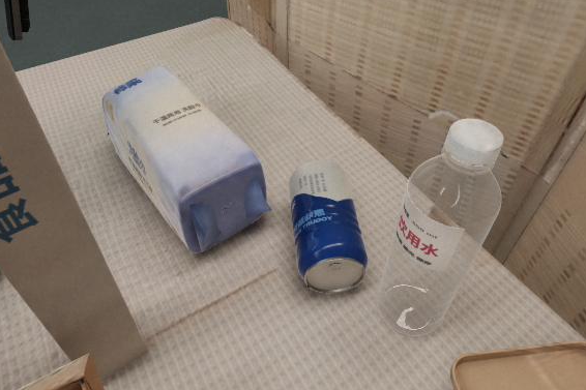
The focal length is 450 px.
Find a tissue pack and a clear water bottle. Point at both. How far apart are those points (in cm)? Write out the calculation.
Tissue pack: pixel (203, 195), depth ≈ 39.1 cm
Clear water bottle: pixel (464, 198), depth ≈ 27.4 cm
Difference in the image plane ≈ 18.0 cm
Depth difference = 39.1 - 27.4 = 11.7 cm
Distance = √(difference in the image plane² + depth difference²) = √(18.0² + 11.7²) = 21.5 cm
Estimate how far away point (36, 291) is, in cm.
27.0
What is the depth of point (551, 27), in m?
0.594
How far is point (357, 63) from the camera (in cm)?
80.1
